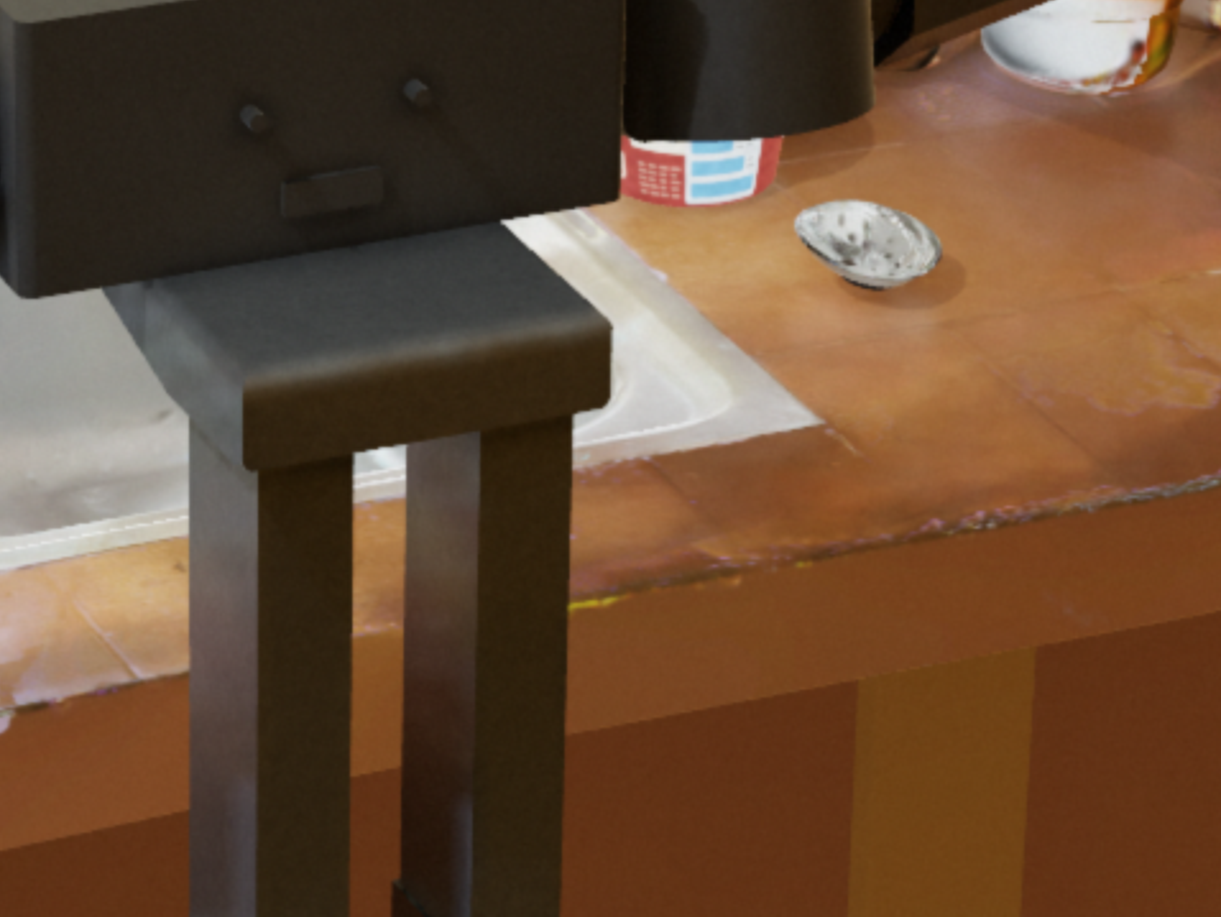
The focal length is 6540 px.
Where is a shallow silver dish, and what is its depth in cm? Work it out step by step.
Position in the image: (897, 249)
Edge pixels: (794, 220), (934, 267)
Apparent span = √((934 − 794)² + (267 − 220)²) = 148 px
Physical span ≈ 7.4 cm
Distance = focal length × physical span ÷ apparent span = 6540 × 7.4 ÷ 148 = 327.0 cm
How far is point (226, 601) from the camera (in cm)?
257.3
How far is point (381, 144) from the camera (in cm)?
258.6
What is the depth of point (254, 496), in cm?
252.5
